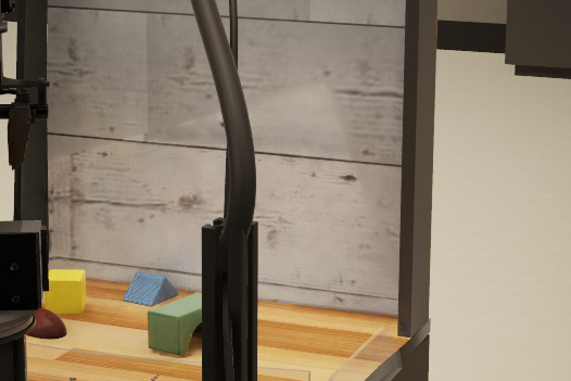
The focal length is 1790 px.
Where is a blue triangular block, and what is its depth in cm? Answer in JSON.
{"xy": [148, 287], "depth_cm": 144.0}
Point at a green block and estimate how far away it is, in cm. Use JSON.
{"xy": [176, 319], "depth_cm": 129.9}
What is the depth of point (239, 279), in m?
0.80
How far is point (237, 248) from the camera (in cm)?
79.8
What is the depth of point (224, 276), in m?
0.81
